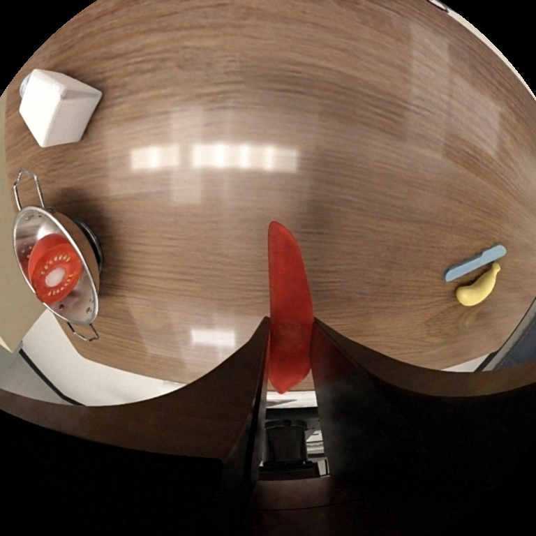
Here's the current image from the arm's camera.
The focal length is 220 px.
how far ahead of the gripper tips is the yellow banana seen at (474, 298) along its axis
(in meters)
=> 0.020
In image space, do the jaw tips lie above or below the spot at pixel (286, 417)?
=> Above
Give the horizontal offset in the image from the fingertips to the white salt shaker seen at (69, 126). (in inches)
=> left by 4.9
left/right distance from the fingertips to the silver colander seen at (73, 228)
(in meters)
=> left by 0.131
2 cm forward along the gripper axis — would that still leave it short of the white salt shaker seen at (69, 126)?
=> Yes
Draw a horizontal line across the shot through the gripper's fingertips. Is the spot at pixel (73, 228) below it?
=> No
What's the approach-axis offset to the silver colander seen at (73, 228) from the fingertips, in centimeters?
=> 2.3
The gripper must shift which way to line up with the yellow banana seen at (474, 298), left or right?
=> right
